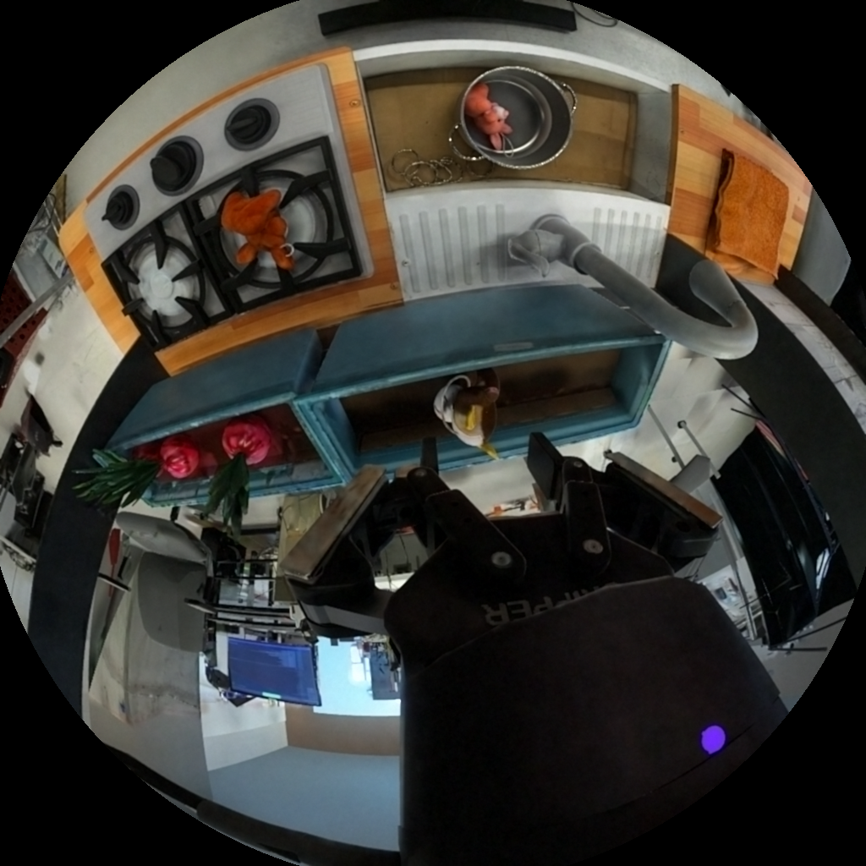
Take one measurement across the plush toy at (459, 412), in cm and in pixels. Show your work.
Actual size ≈ 4.1 cm
Edges: (435, 412), (496, 413)
Size in the image = √((496 − 435)² + (413 − 412)²) = 61 px
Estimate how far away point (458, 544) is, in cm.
8.0
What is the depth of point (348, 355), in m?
0.208
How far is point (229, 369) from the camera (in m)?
0.233
